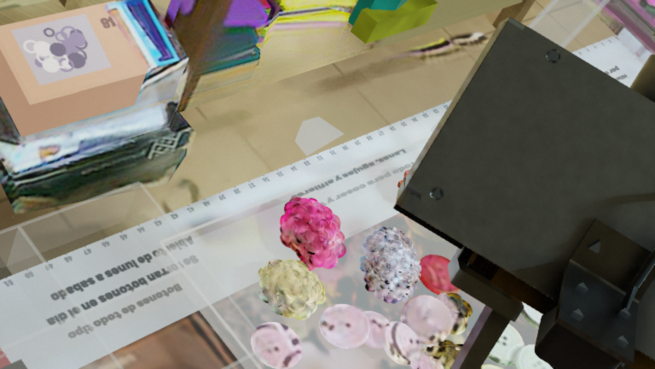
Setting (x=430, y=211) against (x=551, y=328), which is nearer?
(x=551, y=328)

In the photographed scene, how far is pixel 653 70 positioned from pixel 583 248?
0.065 metres

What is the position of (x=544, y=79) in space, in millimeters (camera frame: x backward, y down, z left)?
(-365, -35, -72)

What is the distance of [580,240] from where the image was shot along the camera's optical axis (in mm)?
370

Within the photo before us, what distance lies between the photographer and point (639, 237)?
36.8cm

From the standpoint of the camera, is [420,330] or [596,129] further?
[420,330]

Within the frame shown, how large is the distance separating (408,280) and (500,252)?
0.558 feet

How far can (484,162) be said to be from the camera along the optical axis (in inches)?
14.56

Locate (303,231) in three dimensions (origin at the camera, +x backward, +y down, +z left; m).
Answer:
(-0.532, 0.023, 0.012)

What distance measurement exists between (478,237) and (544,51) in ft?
0.216

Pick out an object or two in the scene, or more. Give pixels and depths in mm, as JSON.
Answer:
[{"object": "loose button", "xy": [431, 321], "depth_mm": 532}]

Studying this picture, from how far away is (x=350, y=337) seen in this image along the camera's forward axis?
19.97 inches

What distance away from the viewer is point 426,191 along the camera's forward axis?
0.372 meters

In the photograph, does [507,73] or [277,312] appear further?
[277,312]

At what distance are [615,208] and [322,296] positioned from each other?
0.596ft

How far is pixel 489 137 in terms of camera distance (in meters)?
0.369

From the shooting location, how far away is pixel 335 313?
0.515 m

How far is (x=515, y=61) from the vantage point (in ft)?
1.199
